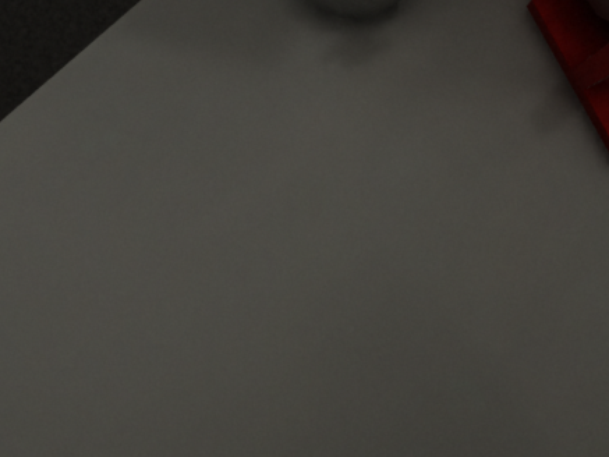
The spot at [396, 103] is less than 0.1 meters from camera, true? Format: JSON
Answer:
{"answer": false}
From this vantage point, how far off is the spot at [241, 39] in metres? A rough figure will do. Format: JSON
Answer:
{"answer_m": 0.21}
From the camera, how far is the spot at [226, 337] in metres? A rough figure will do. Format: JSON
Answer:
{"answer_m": 0.21}
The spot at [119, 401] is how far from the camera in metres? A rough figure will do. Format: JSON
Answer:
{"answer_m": 0.21}
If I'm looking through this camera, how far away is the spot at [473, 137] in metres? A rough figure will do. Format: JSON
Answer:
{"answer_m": 0.21}
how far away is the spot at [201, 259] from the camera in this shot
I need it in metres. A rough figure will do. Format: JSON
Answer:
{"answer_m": 0.21}
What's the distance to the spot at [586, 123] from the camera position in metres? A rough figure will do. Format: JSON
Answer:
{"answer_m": 0.20}
